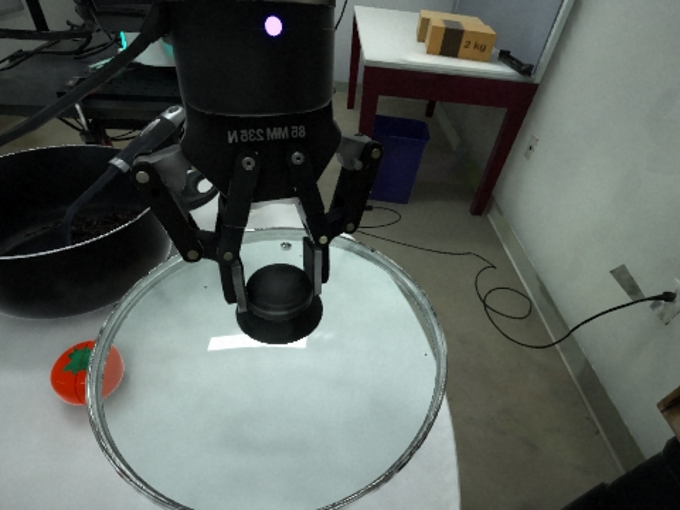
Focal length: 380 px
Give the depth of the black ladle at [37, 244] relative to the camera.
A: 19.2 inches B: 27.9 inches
A
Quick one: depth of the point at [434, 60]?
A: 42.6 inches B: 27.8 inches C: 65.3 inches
C
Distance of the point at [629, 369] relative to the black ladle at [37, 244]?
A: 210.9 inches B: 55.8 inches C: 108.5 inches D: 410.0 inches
B
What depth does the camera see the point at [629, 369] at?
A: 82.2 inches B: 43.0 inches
B
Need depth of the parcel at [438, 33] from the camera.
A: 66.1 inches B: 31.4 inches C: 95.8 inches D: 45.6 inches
A
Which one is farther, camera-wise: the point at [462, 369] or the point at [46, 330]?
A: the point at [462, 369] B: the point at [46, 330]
A
